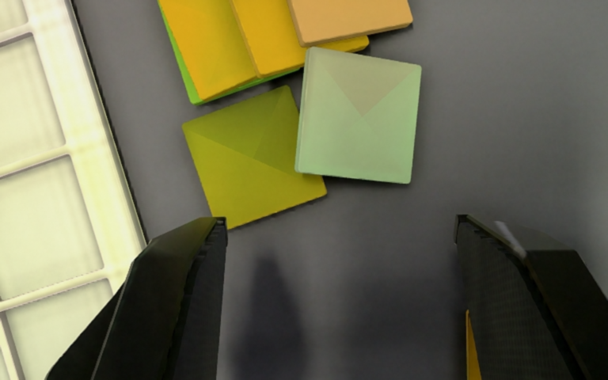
Prompt: Say whether I should move up or down, in my camera's view, to point at the point at (450, 323). Tell me briefly.
Response: Camera frame says down.

Prompt: Is 15 cm more than the distance from the fingertips to the point at (131, 130)?
Response: yep

Prompt: how much further forward from the jaw tips to the point at (195, 66)
No need to be exact. Tell me briefly.
Response: Around 4 cm forward.

Prompt: Test item: indicate whether the point at (195, 66) is located left or right of the gripper. Tell me briefly.
Response: Left for the point at (195, 66).

Prompt: How far left/right must the TCP travel to sit in line with the point at (450, 323)? No need to be exact. Tell me briefly.
Response: My estimate is 3 cm to the right.

